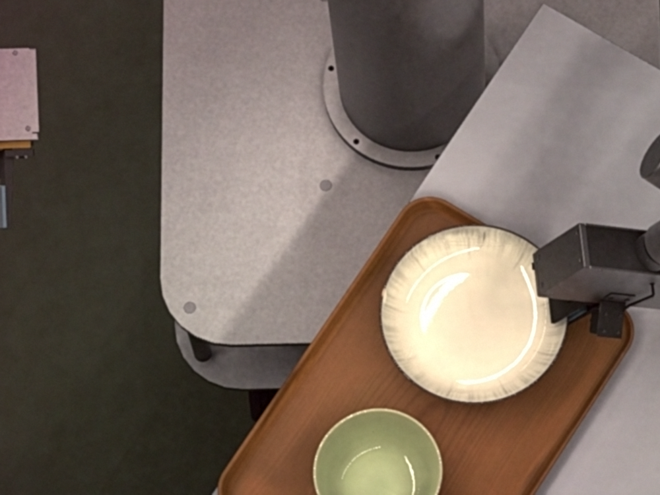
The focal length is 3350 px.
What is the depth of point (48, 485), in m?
3.893
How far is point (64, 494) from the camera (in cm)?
388.9
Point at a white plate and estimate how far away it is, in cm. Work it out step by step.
Location: (480, 276)
Edges: (433, 232), (506, 399)
Size in pixels = √((506 - 433)² + (399 - 232)²) = 182 px
Actual size ≈ 17.9 cm
Depth = focal length × actual size / size in pixels = 3350 × 17.9 / 182 = 329.5 cm
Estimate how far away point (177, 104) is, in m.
3.598
